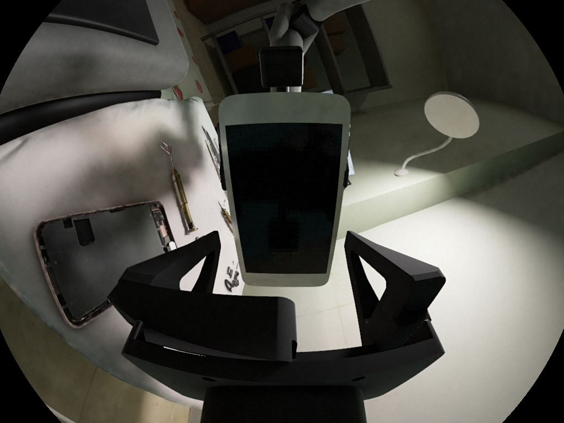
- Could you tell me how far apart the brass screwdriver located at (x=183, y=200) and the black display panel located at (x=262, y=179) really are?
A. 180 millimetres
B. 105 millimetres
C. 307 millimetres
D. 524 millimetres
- A
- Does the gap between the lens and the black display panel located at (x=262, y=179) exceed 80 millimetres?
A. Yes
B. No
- A
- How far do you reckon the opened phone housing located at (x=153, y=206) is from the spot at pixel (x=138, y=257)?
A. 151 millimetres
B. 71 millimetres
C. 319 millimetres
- B
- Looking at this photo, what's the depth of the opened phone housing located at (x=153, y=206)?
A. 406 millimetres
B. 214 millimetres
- B
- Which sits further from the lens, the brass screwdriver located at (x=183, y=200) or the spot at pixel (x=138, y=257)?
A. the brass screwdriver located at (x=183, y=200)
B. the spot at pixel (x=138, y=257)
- A
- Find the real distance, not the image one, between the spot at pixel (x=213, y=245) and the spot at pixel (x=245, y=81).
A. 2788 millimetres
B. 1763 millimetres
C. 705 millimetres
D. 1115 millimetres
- B
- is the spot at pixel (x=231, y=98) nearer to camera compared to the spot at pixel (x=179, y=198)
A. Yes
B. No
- A
